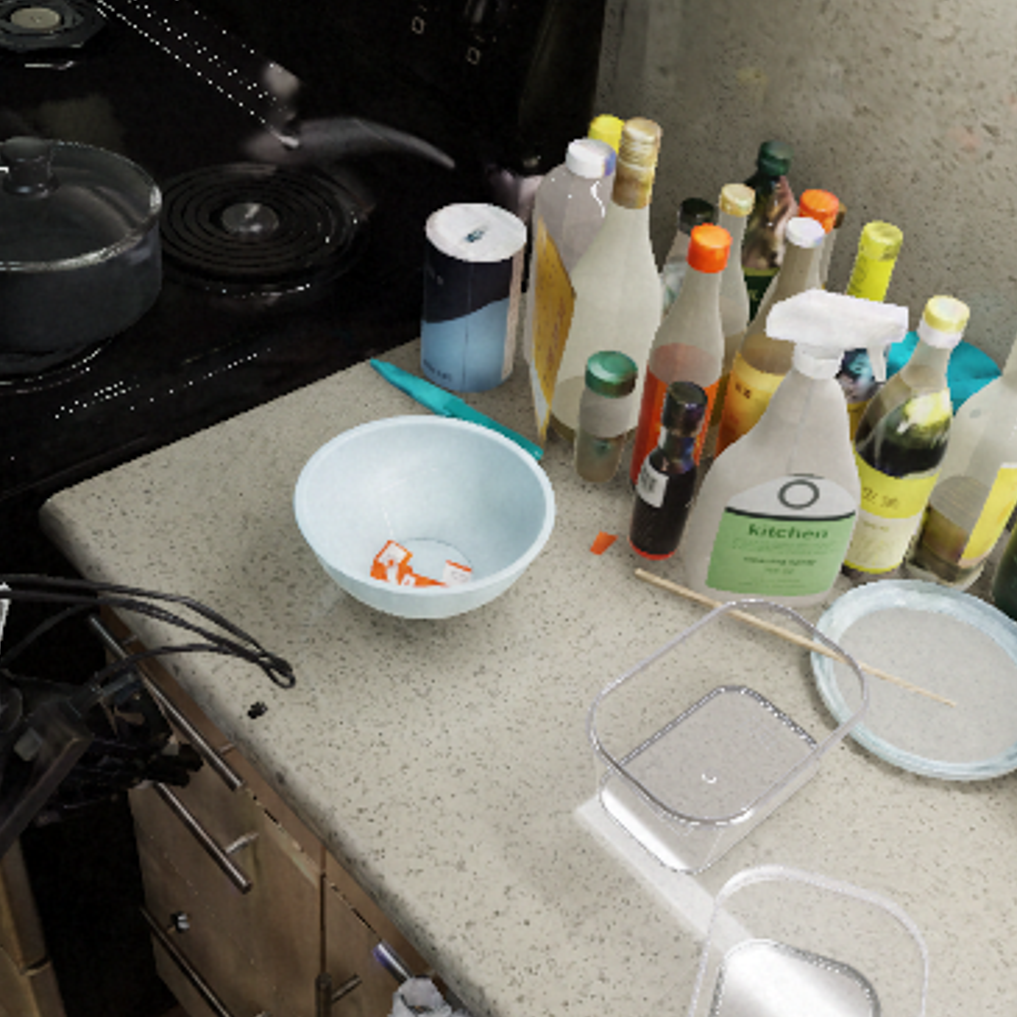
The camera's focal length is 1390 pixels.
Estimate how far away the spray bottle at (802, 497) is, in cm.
103.8
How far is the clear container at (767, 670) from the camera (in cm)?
96.5
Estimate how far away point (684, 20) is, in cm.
122.5
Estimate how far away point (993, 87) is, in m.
1.035
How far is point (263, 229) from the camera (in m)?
1.268
